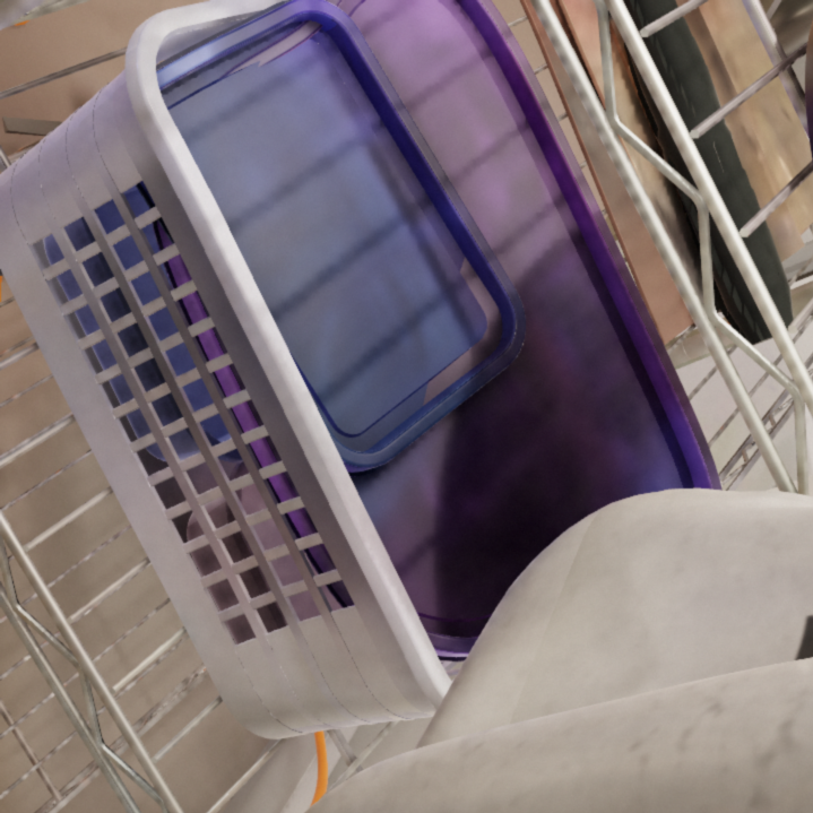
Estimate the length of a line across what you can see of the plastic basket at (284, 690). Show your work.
Real size ≈ 25.4 cm
Edge pixels: (125, 67), (304, 734)
Size in the image = √((304 − 125)² + (734 − 67)²) = 691 px
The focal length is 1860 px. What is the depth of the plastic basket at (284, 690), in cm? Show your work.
Distance from the camera = focal length × real size ÷ size in the image = 1860 × 25.4 ÷ 691 = 68.4 cm
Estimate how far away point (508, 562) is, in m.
0.721
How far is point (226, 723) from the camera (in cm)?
169.8
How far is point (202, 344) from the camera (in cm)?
66.7
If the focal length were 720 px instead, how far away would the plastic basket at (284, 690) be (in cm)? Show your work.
Distance from the camera = focal length × real size ÷ size in the image = 720 × 25.4 ÷ 691 = 26.5 cm
